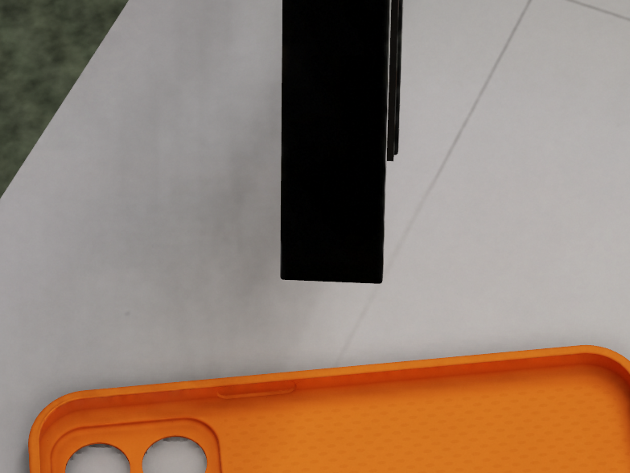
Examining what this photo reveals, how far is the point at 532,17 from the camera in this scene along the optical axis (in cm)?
72.8

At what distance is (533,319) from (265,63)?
4.35 inches

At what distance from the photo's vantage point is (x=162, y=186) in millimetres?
698

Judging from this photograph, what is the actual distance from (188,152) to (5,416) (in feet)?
0.31

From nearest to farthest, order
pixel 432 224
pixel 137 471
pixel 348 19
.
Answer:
pixel 348 19 → pixel 137 471 → pixel 432 224

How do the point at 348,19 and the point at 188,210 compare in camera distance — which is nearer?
the point at 348,19

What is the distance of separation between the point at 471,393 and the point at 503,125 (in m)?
0.09

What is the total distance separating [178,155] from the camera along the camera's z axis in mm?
704

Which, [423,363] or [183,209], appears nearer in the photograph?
[423,363]

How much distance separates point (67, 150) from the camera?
2.316 ft

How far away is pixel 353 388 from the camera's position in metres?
0.66

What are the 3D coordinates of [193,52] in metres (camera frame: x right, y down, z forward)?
(-0.034, -0.051, 0.724)

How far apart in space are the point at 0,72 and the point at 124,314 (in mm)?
870

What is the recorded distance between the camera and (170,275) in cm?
68.2

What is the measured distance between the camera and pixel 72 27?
1.54 metres

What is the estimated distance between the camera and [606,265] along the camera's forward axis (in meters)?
0.68

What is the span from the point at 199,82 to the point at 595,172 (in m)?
0.11

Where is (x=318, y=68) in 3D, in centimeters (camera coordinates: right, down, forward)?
(0.1, -3.4, 53.3)

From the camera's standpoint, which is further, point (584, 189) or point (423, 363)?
point (584, 189)

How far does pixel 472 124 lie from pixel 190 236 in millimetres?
83

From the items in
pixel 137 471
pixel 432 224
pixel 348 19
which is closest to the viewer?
pixel 348 19

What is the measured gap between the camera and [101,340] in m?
0.67

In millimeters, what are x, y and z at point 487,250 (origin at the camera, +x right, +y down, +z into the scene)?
(45, 4, 684)
